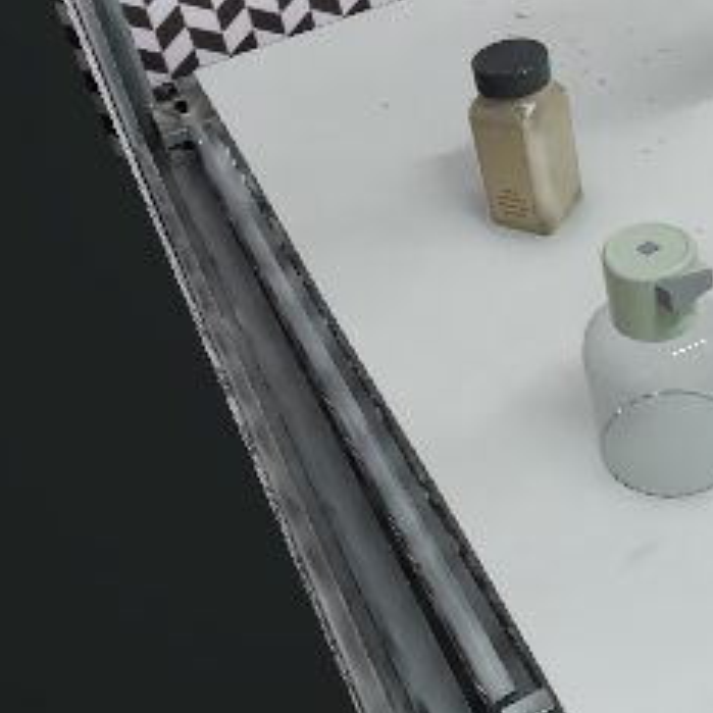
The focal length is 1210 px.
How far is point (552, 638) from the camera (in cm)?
47.5
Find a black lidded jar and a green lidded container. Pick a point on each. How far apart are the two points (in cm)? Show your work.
Black lidded jar: pixel (533, 179), depth ≈ 66.9 cm
Green lidded container: pixel (671, 420), depth ≈ 49.3 cm
Offset across the image ≈ 11.3 cm
Depth offset = 66.9 - 49.3 = 17.6 cm
Distance = sqrt(offset across the image^2 + depth offset^2) = sqrt(11.3^2 + 17.6^2) = 20.9 cm
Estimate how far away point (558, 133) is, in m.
0.674
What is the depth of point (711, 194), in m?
0.703
